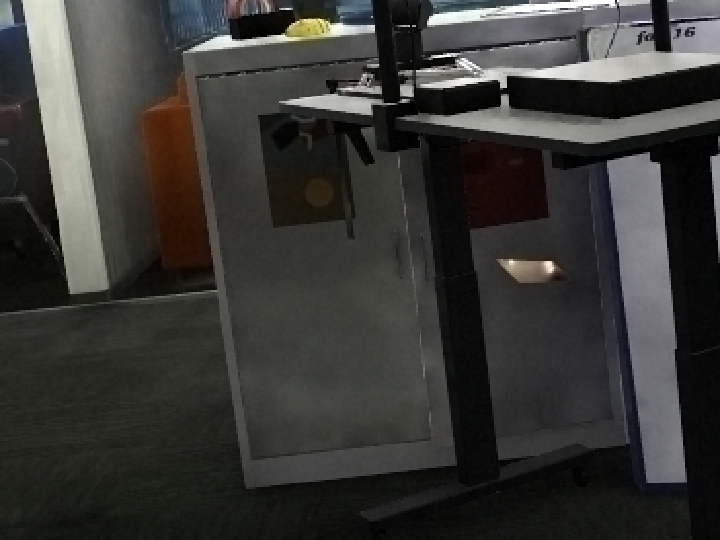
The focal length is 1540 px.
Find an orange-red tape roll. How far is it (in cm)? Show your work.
Position in the image: (272, 20)
Edges: (230, 16), (292, 7)
Apparent size = sqrt((292 - 230)^2 + (16 - 7)^2) = 63 px
Real size ≈ 15.5 cm
Depth = focal length * real size / apparent size = 1540 * 15.5 / 63 = 378.9 cm
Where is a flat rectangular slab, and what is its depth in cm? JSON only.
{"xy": [660, 78], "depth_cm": 247.2}
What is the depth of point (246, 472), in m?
3.679
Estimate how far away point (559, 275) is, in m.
3.616
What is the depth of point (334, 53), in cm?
351.6
